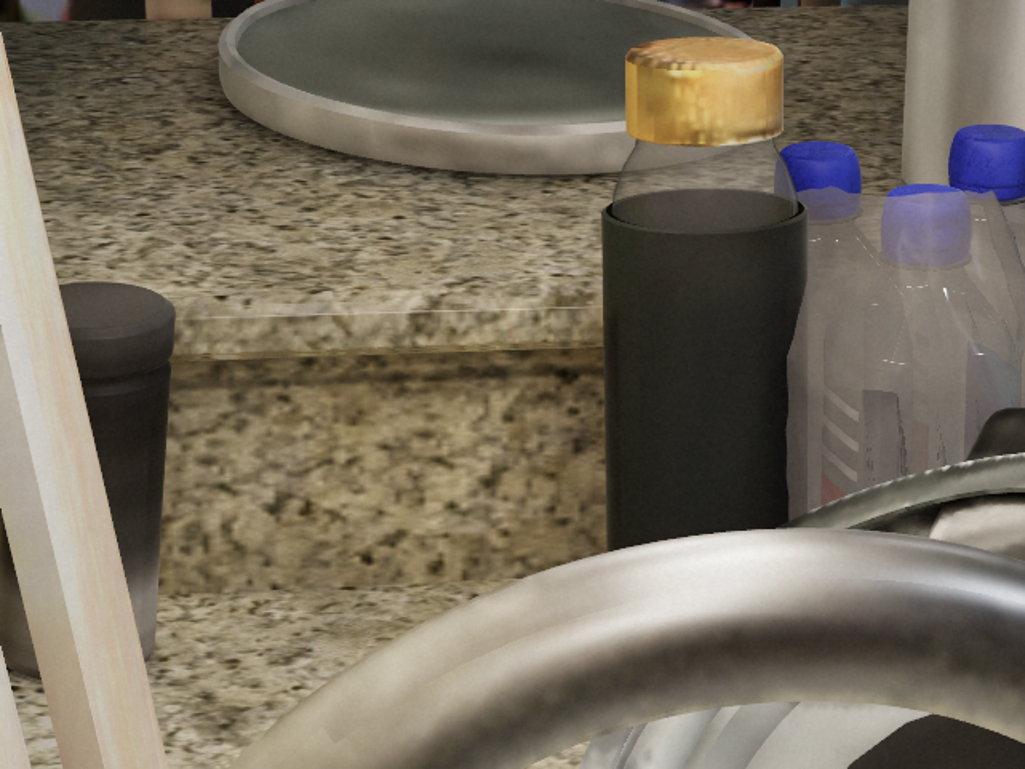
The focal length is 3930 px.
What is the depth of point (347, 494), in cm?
148.2
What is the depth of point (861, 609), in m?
0.523
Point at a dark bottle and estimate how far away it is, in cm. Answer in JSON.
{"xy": [685, 341], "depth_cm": 133.1}
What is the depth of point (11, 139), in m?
0.917
